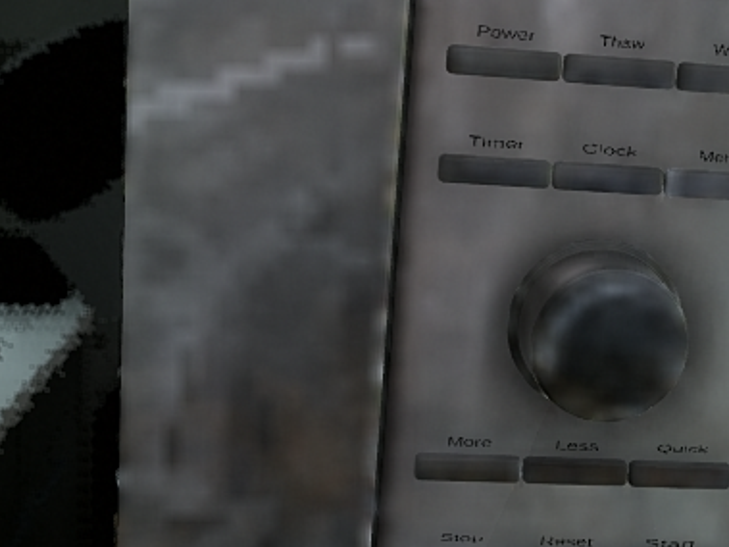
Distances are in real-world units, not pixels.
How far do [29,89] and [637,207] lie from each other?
0.384ft

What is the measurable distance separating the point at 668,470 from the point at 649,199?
0.189 feet

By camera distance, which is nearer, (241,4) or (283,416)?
(241,4)

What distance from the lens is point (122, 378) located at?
208 millimetres

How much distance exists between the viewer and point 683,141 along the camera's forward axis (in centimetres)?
20.0

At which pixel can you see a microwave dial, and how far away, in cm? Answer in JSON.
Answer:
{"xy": [610, 322], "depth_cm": 19.4}

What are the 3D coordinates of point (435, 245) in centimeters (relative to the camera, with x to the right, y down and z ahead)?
(1.4, -0.6, 20.4)

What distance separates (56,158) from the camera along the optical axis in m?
0.196

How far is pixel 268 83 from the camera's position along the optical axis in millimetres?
193

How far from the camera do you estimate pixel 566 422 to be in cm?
21.5

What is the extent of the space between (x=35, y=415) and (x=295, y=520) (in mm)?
55

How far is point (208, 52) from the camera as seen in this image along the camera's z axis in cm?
19.2

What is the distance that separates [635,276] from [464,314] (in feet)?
0.116

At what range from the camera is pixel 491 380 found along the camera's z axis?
21.2cm

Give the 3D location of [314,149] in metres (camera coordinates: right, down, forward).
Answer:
(-0.009, -0.023, 0.196)

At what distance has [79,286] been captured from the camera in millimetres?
203
